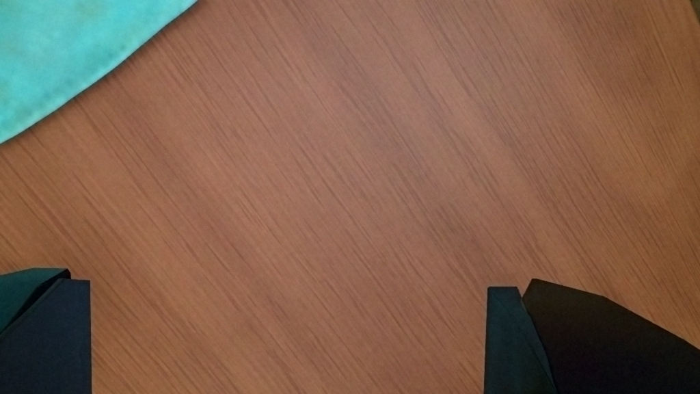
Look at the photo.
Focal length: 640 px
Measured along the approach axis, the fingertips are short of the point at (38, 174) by 5.9 centimeters.
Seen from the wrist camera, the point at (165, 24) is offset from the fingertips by 3.0 centimeters to the left.
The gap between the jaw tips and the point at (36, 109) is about 8.0 centimeters.
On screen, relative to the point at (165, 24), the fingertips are lower.
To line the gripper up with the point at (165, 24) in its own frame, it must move 2.8 centimeters up.
